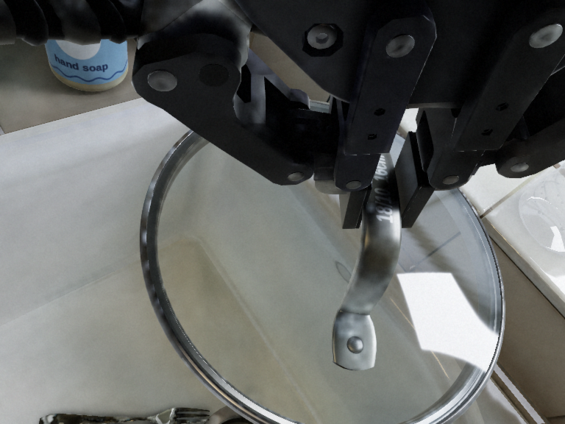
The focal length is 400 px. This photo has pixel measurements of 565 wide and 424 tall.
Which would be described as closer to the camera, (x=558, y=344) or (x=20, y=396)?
(x=558, y=344)

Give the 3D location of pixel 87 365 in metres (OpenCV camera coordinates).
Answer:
(-0.228, 0.179, 0.468)

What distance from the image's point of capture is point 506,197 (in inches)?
12.22

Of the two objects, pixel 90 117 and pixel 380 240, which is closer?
pixel 380 240

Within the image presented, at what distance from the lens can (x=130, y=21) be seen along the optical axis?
0.293 feet

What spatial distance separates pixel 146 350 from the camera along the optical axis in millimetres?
496

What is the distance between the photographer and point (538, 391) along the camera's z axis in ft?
1.029

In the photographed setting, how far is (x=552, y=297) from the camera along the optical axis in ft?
0.904

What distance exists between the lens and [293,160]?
0.112 metres

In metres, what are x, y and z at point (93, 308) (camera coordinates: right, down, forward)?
(-0.234, 0.119, 0.499)

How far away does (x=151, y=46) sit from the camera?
0.078 meters

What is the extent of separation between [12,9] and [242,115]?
1.85 inches

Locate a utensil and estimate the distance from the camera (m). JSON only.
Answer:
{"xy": [61, 418], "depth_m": 0.432}

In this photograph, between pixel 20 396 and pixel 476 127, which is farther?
pixel 20 396

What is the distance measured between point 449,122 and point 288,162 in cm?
4.3

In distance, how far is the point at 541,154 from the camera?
110mm

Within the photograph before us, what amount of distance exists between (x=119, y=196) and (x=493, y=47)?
399 mm
